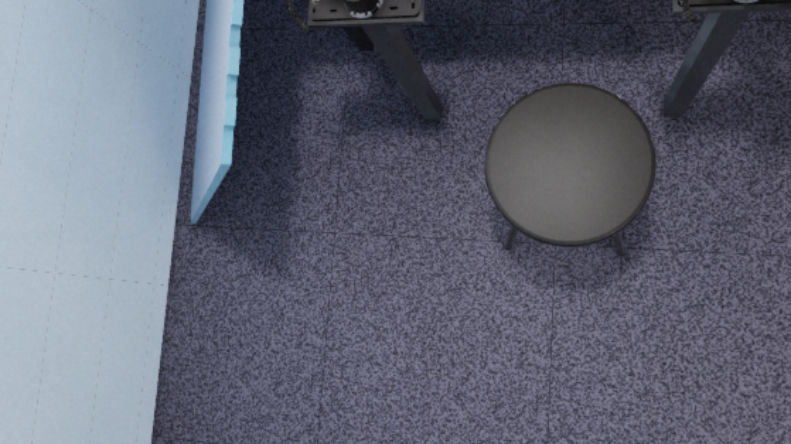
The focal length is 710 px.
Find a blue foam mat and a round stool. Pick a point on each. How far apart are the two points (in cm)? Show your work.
Blue foam mat: pixel (234, 6), depth ≈ 114.8 cm
Round stool: pixel (570, 133), depth ≈ 144.6 cm
Gap across the image ≈ 64.0 cm
Depth gap = 144.6 − 114.8 = 29.8 cm
Total distance = √(gap across the image² + depth gap²) = √(64.0² + 29.8²) = 70.6 cm
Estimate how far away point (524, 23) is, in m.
1.97
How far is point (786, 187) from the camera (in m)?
1.76
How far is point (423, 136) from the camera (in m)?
1.98
